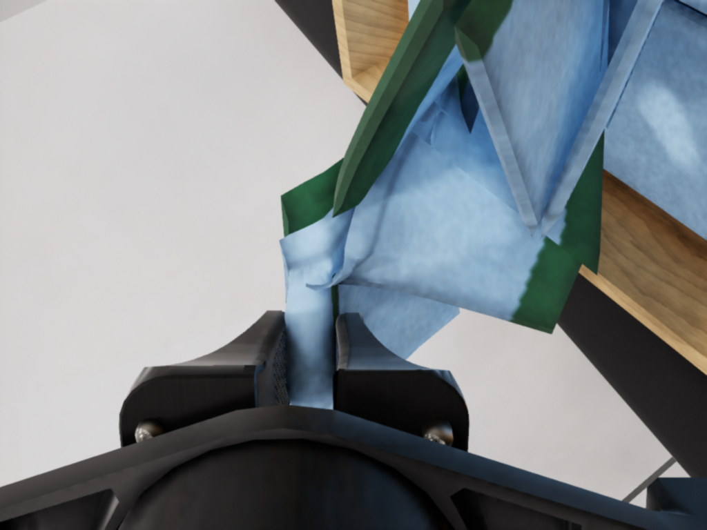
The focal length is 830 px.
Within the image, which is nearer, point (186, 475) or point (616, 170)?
point (186, 475)

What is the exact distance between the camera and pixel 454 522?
0.126 m

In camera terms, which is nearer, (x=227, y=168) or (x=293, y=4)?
(x=227, y=168)

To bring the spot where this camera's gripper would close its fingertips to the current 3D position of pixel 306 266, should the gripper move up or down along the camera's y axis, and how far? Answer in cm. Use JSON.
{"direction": "up", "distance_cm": 2.3}

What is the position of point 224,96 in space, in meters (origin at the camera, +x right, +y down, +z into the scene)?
(-0.073, -0.095, 0.471)

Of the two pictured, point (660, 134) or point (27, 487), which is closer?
point (27, 487)

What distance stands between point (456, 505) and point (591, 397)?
30.2cm

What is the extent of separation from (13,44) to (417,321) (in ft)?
1.107

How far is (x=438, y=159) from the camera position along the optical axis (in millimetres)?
217

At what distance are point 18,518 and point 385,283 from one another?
4.22 inches

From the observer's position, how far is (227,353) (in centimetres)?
17.2

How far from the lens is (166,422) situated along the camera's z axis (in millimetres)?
144

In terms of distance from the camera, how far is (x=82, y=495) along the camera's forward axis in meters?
0.124

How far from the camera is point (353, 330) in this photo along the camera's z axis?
0.191 meters

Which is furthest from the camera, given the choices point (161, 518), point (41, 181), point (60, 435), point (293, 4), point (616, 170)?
point (293, 4)

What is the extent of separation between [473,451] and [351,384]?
0.876 feet

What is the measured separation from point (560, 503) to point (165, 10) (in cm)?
43.9

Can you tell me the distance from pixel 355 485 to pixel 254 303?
307 millimetres

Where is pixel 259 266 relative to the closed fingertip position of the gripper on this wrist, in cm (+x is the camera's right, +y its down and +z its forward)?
(-3.8, -2.3, 21.0)

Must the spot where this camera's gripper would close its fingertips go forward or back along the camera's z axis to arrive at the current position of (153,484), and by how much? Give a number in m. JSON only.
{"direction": "back", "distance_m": 0.092}

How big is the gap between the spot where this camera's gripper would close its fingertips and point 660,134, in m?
0.138

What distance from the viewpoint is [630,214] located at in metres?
0.309

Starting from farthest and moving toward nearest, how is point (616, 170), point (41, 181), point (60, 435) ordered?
point (41, 181)
point (60, 435)
point (616, 170)

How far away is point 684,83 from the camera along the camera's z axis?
0.249 meters

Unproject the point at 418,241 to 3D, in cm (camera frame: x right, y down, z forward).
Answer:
(1.7, -0.6, 21.4)

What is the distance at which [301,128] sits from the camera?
1.525 feet

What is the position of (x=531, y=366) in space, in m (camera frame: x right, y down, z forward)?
(0.089, 0.050, 0.414)
